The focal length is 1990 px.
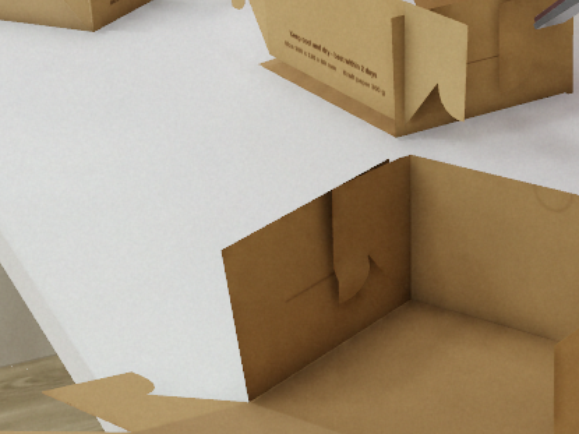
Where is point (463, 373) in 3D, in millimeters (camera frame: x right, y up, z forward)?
(80, -72, 908)

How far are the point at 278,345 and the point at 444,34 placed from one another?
291 mm

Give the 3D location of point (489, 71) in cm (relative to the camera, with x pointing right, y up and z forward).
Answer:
(12.0, 8.8, 120.1)

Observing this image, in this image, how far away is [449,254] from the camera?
0.957m

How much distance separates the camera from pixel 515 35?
1.199 meters

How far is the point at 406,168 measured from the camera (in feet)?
3.135

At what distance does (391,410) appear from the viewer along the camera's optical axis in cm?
88.0

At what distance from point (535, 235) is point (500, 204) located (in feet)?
0.074

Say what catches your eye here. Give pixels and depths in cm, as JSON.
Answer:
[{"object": "open brown cardboard box", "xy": [452, 328], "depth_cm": 94.9}]

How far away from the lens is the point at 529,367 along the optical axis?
0.908 m

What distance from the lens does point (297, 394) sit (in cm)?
90.0

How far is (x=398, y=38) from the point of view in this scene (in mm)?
1160

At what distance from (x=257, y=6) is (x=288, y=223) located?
0.431m

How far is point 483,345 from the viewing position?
0.932m
